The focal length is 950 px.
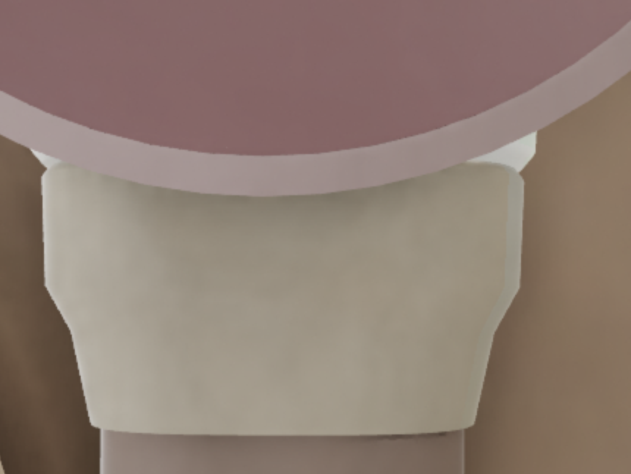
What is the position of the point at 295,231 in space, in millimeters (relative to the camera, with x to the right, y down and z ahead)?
(-2, -1, 111)

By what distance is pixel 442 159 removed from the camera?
0.07 m

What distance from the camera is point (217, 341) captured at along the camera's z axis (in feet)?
0.37

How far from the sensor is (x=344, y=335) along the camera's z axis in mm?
113

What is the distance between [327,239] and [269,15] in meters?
0.04

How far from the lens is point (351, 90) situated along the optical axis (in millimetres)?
73

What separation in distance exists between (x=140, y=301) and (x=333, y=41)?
5.1 centimetres

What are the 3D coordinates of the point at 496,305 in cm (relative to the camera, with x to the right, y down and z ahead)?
(2.3, 0.9, 11.8)

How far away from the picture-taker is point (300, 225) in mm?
111

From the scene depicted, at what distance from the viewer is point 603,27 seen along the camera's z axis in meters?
0.07

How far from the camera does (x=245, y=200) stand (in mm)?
111

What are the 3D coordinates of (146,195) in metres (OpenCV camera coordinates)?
(-0.020, -0.005, 0.112)

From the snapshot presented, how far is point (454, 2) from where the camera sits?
0.239 feet

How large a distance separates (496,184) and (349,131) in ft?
0.16

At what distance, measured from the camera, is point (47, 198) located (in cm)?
11.9
